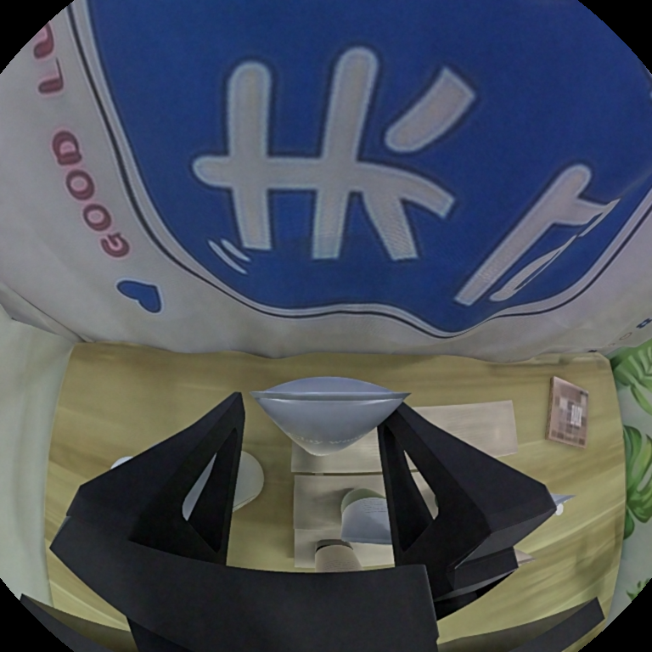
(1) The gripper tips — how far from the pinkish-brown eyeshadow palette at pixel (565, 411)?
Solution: roughly 436 millimeters
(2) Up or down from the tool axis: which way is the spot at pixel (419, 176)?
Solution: up
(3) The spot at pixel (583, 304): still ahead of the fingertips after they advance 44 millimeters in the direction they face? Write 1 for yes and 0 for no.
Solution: 1
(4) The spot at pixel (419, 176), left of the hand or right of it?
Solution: right
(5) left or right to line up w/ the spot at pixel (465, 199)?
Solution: right
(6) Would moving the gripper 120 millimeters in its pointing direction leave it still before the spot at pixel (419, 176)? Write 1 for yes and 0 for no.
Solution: 0
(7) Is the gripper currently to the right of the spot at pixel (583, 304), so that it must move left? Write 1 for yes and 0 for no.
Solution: 0
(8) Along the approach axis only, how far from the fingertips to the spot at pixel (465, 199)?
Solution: roughly 44 millimeters
